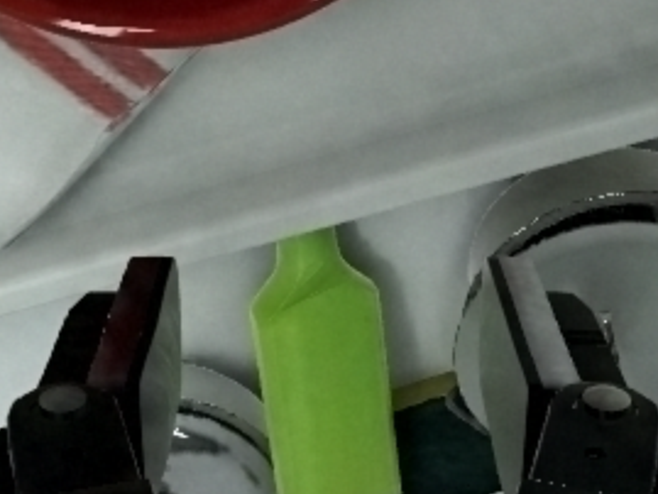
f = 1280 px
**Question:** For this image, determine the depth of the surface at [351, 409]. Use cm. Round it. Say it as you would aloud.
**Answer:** forty-four centimetres

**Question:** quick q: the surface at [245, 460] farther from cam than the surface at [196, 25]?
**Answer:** yes

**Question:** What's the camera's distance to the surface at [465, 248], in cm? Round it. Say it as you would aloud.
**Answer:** forty-four centimetres

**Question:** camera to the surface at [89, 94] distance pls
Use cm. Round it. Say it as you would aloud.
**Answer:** thirty-nine centimetres

